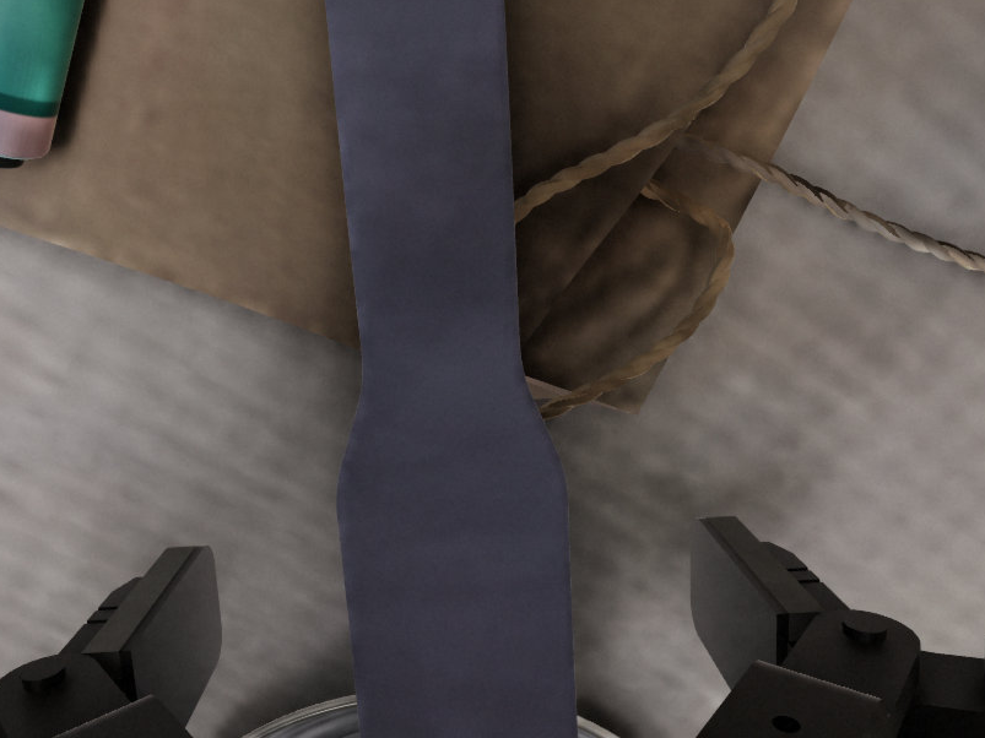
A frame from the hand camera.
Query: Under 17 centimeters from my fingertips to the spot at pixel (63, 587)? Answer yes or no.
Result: yes
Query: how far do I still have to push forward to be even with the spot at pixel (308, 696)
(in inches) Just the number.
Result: 1.2
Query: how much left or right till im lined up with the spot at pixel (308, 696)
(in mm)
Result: 34 to the left
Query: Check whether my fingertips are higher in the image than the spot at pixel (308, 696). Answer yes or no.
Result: yes
